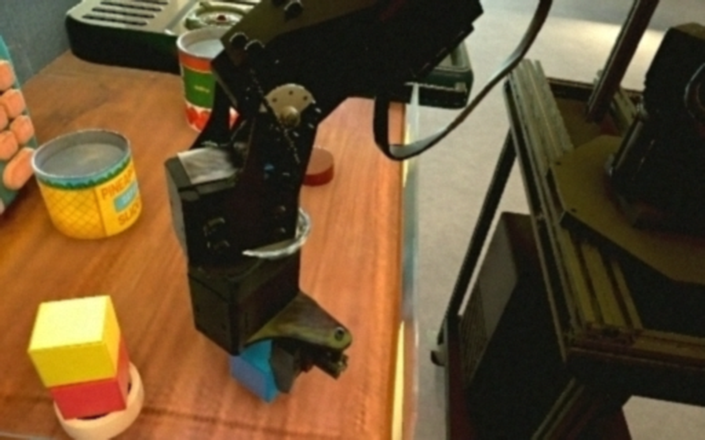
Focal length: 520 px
depth order the ring at pixel (97,431) vs the point at (14,135) - farther ... The point at (14,135)
nearer item, the point at (123,323) vs the red cube at pixel (108,402) ... The red cube at pixel (108,402)
camera range to the point at (55,66) ... 22.6 inches
z offset the point at (372,208) from the point at (306,54) ... 10.8 inches
depth of the point at (208,303) ... 8.7 inches
